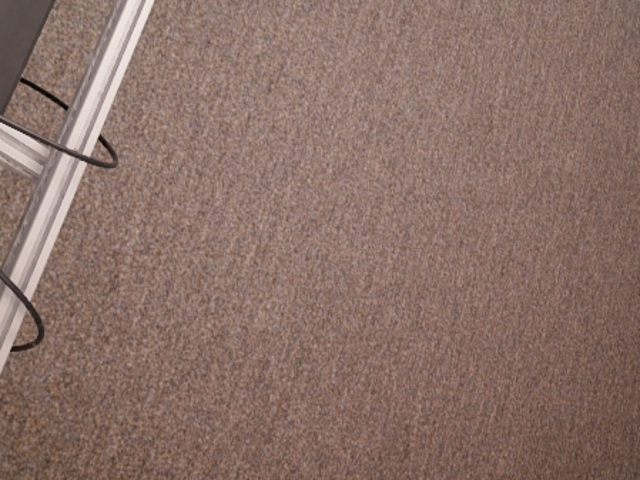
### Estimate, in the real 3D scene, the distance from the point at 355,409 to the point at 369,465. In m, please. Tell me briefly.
approx 0.09 m

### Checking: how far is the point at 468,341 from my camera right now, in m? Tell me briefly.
About 1.85 m.

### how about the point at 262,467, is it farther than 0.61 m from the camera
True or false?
True

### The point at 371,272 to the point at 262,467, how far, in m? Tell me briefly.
That's roughly 0.36 m.

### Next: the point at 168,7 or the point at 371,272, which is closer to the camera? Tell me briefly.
The point at 168,7.

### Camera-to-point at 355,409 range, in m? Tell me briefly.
1.65 m, roughly.

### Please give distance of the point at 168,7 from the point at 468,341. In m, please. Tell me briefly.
It's about 0.77 m.

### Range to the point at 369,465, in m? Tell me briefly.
1.66 m.

